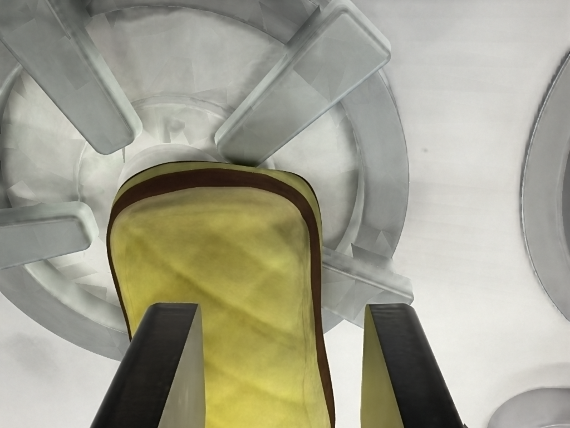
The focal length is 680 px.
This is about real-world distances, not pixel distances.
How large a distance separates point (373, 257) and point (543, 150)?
0.057 metres

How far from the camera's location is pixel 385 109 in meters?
0.178

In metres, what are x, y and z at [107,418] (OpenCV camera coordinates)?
(-0.018, 0.021, 0.069)

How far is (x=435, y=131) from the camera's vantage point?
19.4 centimetres

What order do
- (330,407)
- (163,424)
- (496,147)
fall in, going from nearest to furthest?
(163,424), (330,407), (496,147)

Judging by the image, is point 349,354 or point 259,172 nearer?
point 259,172

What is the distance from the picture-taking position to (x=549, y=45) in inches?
7.14

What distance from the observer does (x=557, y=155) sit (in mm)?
194

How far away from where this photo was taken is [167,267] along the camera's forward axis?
0.471 ft

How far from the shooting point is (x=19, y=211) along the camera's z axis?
0.603 feet

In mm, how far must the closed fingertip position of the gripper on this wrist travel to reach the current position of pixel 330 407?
78

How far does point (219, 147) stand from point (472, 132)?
0.242 ft

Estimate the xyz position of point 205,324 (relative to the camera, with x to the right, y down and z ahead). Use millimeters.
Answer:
(-17, 24, 146)

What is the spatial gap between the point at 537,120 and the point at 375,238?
56 millimetres

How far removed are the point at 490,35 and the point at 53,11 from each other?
10.9 cm

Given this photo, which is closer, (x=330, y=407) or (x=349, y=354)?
(x=330, y=407)

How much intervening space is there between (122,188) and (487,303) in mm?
128

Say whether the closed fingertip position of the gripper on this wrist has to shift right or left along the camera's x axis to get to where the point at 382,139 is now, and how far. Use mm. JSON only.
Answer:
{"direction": "right", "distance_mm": 27}

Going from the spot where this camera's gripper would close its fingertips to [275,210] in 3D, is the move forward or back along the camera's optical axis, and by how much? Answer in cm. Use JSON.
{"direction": "forward", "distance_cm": 4.3}

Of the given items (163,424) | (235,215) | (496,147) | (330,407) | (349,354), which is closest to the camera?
(163,424)

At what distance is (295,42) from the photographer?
16.1cm

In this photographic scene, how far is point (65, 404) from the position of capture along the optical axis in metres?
0.247

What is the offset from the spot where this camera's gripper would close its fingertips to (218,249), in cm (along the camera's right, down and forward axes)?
(-1.3, -1.4, 4.2)

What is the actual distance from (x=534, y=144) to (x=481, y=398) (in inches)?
3.97

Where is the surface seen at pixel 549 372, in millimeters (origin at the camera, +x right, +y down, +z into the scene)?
(93, 56, 239)

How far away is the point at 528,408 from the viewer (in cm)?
23.8

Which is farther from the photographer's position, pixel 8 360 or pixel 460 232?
pixel 8 360
